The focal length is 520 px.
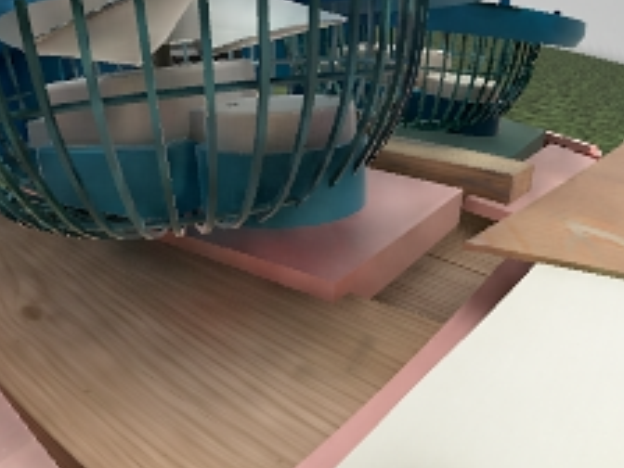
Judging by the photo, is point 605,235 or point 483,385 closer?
point 483,385

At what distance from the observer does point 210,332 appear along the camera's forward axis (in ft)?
0.573

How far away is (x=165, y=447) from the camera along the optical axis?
0.126 m

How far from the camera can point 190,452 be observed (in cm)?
12.6

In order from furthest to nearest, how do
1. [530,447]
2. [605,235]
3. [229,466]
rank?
[605,235] > [229,466] > [530,447]

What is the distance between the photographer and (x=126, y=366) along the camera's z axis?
0.154 m

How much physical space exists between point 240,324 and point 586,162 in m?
0.384

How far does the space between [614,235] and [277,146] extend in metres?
0.141

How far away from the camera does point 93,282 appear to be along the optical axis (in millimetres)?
198

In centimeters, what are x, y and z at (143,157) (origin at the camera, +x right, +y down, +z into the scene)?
(-6.3, -2.9, 18.9)

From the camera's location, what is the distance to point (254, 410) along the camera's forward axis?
0.143 metres

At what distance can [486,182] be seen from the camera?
303mm

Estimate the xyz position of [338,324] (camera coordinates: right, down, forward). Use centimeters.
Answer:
(1.0, 3.2, 18.5)

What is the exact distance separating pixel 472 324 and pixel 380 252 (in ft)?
0.174

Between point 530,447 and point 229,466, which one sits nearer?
point 530,447

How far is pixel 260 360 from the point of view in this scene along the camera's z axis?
16.4 centimetres

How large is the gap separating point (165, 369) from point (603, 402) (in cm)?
12.4

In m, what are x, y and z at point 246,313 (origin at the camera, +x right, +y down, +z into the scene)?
(-0.023, 0.029, 0.187)

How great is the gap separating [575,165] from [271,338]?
353 mm

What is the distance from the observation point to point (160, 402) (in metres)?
0.141

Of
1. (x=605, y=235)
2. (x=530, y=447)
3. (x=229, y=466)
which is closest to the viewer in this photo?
(x=530, y=447)

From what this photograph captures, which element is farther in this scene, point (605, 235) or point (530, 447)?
point (605, 235)

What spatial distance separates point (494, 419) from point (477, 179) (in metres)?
0.224
